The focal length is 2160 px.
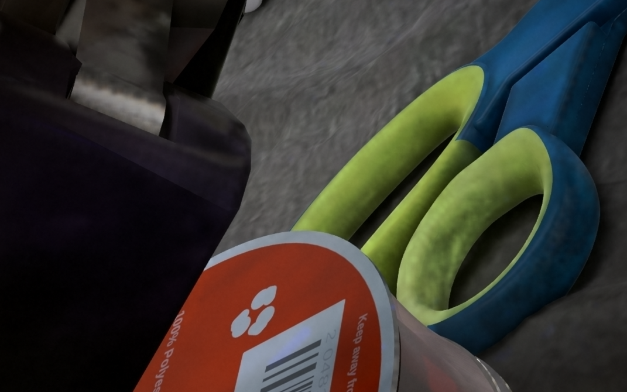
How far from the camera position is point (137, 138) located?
0.199m

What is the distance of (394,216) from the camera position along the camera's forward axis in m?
0.432

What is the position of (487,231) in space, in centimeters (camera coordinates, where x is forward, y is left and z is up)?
(43.0, -3.5, -0.7)

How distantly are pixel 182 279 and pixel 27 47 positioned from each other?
27mm

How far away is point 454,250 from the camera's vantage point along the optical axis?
1.378ft

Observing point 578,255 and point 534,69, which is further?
point 534,69

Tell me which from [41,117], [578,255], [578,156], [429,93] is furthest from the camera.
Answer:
[429,93]

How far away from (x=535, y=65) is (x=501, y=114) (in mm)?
12

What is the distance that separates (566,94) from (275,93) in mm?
132

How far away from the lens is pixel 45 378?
213 mm

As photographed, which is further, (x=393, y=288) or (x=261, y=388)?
(x=393, y=288)

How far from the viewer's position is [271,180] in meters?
0.513

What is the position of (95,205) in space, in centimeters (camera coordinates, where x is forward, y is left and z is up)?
(20.1, 2.0, -0.1)

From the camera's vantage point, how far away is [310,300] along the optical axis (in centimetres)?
31.6

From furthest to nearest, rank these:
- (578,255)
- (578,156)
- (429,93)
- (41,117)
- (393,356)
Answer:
(429,93)
(578,156)
(578,255)
(393,356)
(41,117)

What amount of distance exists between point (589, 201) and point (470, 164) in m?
0.043

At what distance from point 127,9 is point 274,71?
0.338 m

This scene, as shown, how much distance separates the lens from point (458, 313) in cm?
39.1

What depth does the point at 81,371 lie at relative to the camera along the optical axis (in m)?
0.213

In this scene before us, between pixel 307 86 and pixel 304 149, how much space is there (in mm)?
20

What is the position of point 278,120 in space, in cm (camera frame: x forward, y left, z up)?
(53.1, 0.8, 1.9)

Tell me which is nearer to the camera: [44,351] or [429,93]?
[44,351]

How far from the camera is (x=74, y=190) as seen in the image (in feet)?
0.655
